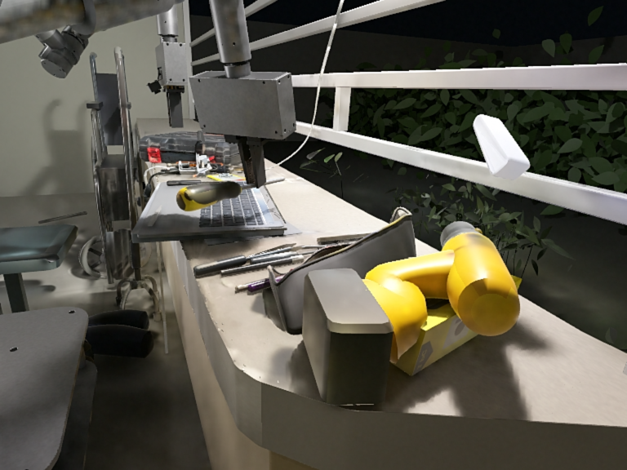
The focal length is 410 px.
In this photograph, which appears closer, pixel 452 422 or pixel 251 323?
pixel 452 422

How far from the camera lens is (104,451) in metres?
0.896

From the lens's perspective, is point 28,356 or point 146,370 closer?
point 28,356

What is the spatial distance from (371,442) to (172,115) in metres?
0.832

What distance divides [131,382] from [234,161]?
686 mm

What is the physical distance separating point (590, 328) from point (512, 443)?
62.32 inches

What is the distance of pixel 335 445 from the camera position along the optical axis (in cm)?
33.0

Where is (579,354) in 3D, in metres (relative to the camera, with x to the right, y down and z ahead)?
(0.255, 0.115, 0.394)

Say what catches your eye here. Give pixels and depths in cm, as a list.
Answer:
- seat [27, 248]: 114.9 cm
- yellow cordless drill [469, 265]: 33.7 cm
- grey clamp [188, 171]: 109.1 cm

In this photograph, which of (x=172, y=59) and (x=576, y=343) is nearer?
(x=576, y=343)

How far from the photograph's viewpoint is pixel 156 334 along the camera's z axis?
1326 mm

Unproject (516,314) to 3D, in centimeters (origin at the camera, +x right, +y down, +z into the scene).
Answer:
(15.8, 6.2, 32.0)

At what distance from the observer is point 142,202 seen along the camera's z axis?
5.961 ft

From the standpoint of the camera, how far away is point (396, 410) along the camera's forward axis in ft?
1.033

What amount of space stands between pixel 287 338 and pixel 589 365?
11.03 inches

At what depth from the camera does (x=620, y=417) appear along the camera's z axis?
1.040 ft

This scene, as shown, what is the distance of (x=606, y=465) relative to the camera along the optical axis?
0.321 meters

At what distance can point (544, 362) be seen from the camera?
0.379 m
